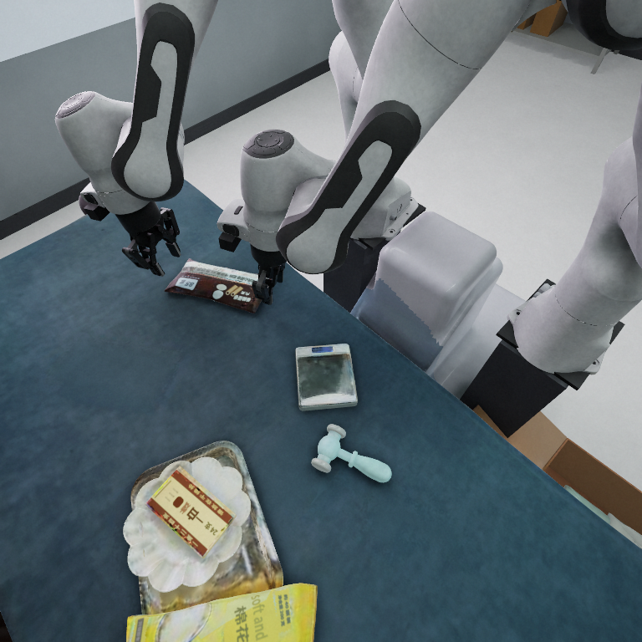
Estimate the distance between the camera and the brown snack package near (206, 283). It's roughly 850 mm from the lens.
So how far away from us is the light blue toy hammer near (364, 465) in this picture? It's roughly 629 mm from the lens.
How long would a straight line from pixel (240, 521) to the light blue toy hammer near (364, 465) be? 204 mm or so.
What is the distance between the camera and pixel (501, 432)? 968 mm from the camera.
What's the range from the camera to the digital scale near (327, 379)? It's about 725 mm away.
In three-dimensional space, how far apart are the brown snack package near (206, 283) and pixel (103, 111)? They're about 354 mm apart.
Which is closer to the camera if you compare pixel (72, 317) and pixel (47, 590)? It looks like pixel (47, 590) is nearer.
